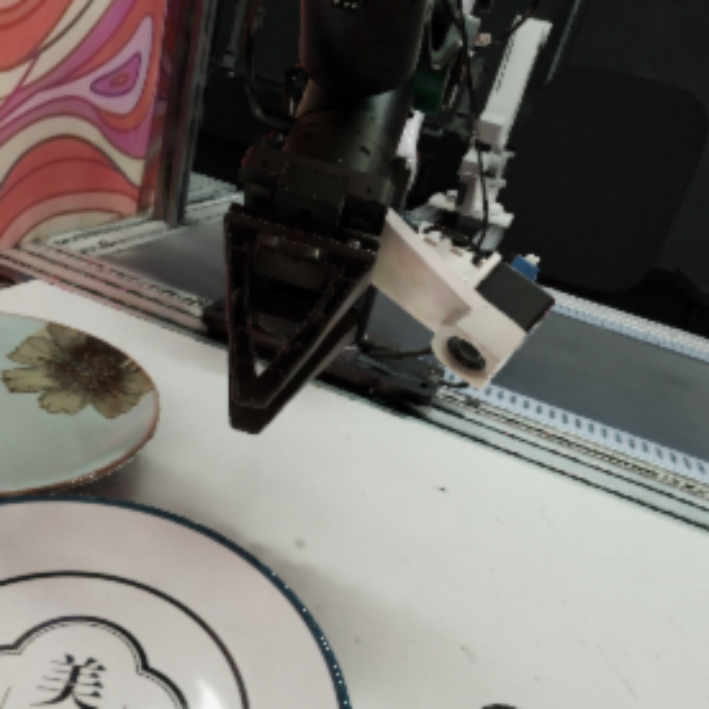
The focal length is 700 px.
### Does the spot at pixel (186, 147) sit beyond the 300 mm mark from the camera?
yes

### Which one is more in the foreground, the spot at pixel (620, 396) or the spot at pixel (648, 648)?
That's the spot at pixel (648, 648).

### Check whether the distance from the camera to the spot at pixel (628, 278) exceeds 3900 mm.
no

